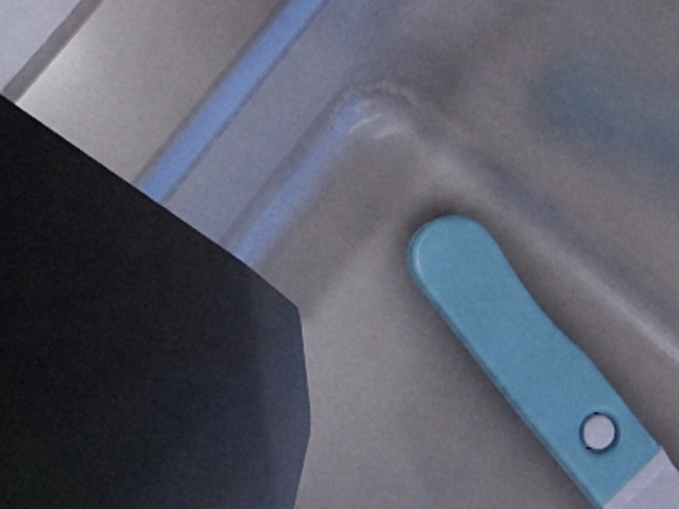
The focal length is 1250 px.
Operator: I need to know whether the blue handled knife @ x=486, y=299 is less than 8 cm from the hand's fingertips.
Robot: no
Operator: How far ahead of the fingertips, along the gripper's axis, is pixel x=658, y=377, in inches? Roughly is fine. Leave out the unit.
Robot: 3
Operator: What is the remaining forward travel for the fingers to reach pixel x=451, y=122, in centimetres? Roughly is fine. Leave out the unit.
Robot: 10
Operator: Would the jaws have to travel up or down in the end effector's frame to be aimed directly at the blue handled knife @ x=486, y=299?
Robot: down
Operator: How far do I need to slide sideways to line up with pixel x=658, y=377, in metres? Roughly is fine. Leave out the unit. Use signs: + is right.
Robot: +0.02
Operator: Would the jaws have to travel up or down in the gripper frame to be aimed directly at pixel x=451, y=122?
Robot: down
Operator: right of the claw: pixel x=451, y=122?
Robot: no
